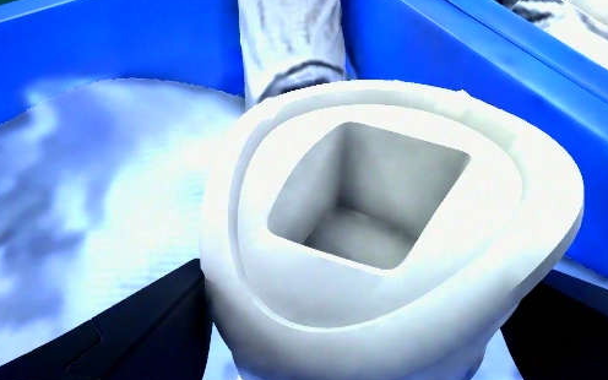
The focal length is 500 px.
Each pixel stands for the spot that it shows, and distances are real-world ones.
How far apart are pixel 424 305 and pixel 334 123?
41mm

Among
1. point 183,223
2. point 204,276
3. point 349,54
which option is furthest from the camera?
point 349,54

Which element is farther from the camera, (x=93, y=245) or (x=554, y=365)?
(x=93, y=245)

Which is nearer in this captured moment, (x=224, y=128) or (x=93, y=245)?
(x=93, y=245)

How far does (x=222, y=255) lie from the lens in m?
0.092

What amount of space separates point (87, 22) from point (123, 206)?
0.099 m

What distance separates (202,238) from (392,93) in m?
0.047

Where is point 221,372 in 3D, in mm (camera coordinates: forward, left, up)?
(218, 36, -79)

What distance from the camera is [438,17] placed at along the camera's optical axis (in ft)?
0.774

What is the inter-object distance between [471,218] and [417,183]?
25 millimetres

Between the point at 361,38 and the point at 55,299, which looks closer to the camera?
the point at 55,299

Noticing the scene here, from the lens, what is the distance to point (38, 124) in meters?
0.282

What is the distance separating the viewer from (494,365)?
219 mm

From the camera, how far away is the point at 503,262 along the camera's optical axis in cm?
6.5

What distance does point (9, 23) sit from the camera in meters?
0.248

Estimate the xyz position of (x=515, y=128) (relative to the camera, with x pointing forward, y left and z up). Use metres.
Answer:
(0.084, -0.035, 0.010)

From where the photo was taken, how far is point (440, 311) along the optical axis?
0.068 m

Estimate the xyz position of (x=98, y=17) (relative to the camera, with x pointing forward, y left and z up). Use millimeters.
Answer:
(269, 109, 92)

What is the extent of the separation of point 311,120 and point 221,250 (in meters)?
0.030

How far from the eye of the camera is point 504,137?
0.084 meters

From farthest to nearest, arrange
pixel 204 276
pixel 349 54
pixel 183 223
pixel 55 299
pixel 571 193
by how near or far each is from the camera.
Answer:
pixel 349 54 > pixel 183 223 > pixel 55 299 > pixel 204 276 > pixel 571 193

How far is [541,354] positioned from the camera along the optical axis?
89mm

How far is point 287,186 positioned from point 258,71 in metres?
0.206
